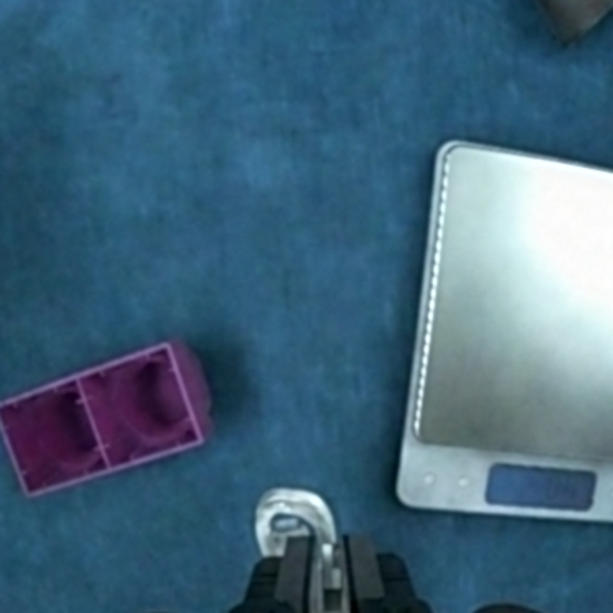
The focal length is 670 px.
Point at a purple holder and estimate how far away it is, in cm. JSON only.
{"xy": [48, 455], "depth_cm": 21.1}
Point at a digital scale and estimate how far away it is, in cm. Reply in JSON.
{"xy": [575, 326], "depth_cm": 21.0}
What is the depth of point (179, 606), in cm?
24.2
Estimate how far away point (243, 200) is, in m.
0.218
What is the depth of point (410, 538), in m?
0.239
